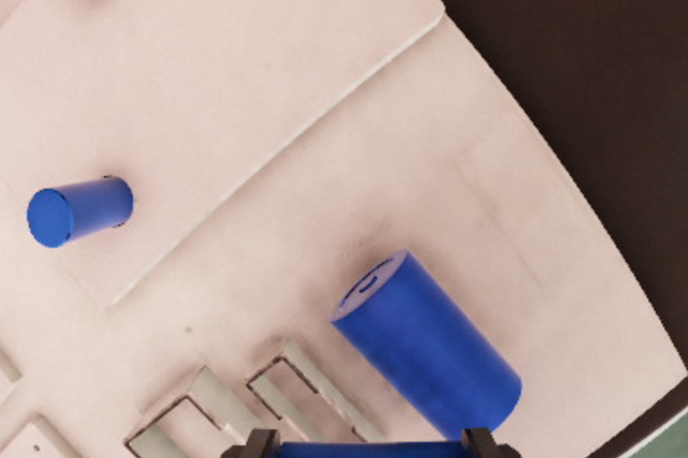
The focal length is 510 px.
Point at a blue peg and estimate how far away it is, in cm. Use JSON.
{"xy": [49, 209], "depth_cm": 11.6}
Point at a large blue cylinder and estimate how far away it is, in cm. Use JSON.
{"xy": [381, 329], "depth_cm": 14.0}
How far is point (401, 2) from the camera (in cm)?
13.9
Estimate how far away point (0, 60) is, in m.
0.141
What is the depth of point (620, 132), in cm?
16.8
